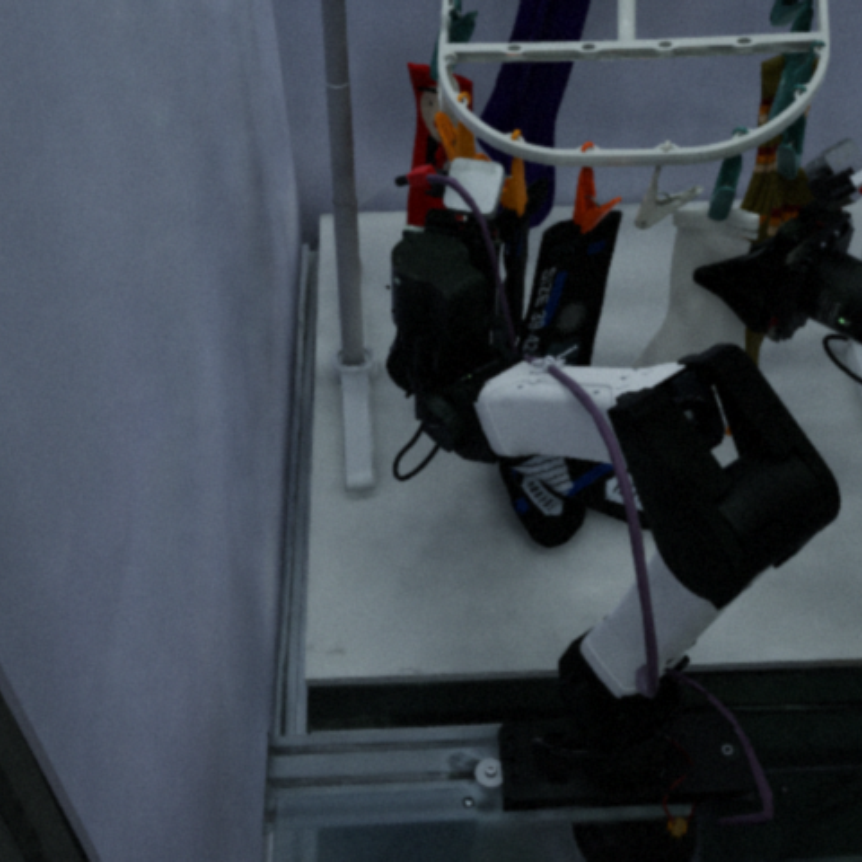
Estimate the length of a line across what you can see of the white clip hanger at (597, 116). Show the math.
Real size ≈ 30.3 cm
Edges: (435, 116), (804, 116)
Size in the image = 804 - 435 = 369 px
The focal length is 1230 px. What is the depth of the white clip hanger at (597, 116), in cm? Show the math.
Depth = focal length × real size / size in the image = 1230 × 30.3 / 369 = 101.0 cm
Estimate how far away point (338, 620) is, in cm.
113.1
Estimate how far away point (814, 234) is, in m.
0.94
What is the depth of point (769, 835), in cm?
97.7
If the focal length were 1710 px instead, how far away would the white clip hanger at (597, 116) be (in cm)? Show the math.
Depth = focal length × real size / size in the image = 1710 × 30.3 / 369 = 140.4 cm
